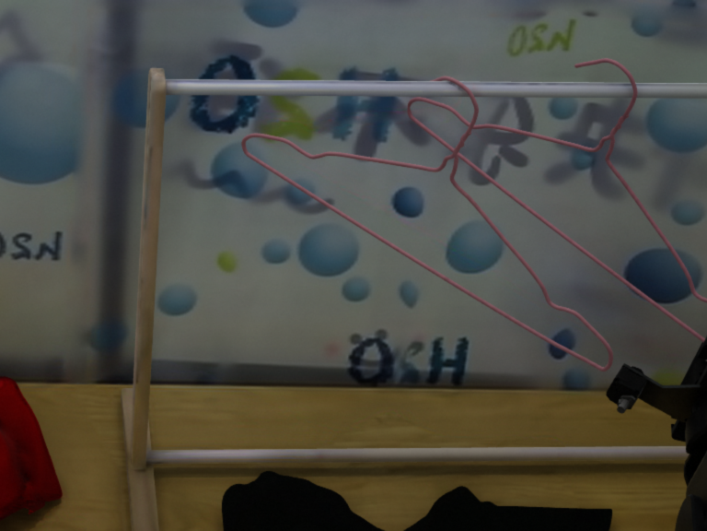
### how far away is the spot at [672, 456] from the camera in this shot
About 2.97 meters from the camera.

### distance camera the pink wire hanger at [618, 124]
I'd say 2.71 meters.

### Straight-line distance, the pink wire hanger at [618, 124] to the spot at [261, 450]?
About 0.48 meters, straight-line.

### How far does the camera sit from the spot at [327, 528]?
The camera is 2.83 meters from the spot at [327, 528].

### How distant is the spot at [553, 342] from the spot at [327, 528]?
Approximately 0.28 meters.

### How far away from the viewer does the spot at [156, 149] sit?
Its depth is about 2.65 meters.

### what depth is the spot at [512, 452] at
2.94 meters or so.

### Roughly how far is the spot at [299, 525] from the spot at [672, 456] in the actual scene?
Roughly 0.39 meters.

